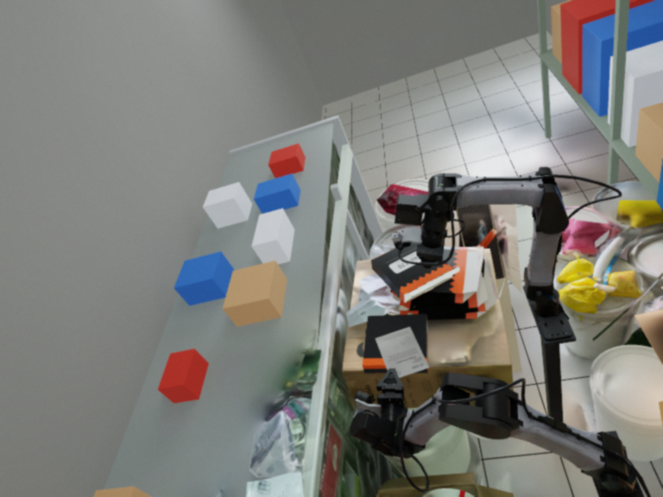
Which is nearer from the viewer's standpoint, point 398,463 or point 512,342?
point 398,463

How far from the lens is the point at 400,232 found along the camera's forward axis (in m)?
1.191

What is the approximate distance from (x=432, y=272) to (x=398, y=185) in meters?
0.995

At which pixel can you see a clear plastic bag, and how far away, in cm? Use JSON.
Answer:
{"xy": [272, 437], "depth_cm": 112.3}

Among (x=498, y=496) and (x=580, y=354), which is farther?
(x=580, y=354)

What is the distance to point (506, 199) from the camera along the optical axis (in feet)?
3.307

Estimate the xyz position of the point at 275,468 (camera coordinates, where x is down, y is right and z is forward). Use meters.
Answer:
(0.527, -0.133, 1.084)

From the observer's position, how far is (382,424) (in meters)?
1.044

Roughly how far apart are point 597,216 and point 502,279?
79.5 centimetres

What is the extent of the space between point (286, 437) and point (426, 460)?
49.0 centimetres

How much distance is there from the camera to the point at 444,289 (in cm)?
136.8

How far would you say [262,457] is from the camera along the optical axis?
1096 millimetres

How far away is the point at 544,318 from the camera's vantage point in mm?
1256

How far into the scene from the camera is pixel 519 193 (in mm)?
990

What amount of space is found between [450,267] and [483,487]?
61.8 cm

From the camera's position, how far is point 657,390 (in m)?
1.571

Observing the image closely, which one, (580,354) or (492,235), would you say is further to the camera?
(580,354)

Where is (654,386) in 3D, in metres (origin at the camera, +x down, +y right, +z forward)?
(0.482, 1.132, 1.584)

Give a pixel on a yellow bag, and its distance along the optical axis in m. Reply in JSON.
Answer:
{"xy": [587, 290], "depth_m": 1.851}
